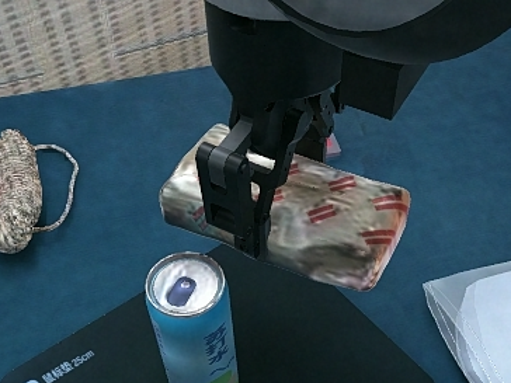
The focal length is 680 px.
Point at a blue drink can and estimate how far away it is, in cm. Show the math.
Position in the image: (184, 333)
Endpoints: (156, 336), (232, 326)
Size in pixels = sqrt((232 - 156)^2 + (336 - 326)^2) = 77 px
Real size: about 5.4 cm
Depth = focal length * real size / size in pixels = 680 * 5.4 / 77 = 47.7 cm
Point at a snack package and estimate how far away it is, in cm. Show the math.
Position in the image: (346, 234)
Endpoints: (315, 280), (350, 172)
Size in pixels = sqrt((350 - 315)^2 + (280 - 172)^2) = 114 px
Real size: about 7.1 cm
Depth = focal length * real size / size in pixels = 680 * 7.1 / 114 = 42.4 cm
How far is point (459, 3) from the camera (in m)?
0.151
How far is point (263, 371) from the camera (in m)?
0.578
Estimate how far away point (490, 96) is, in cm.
79.6
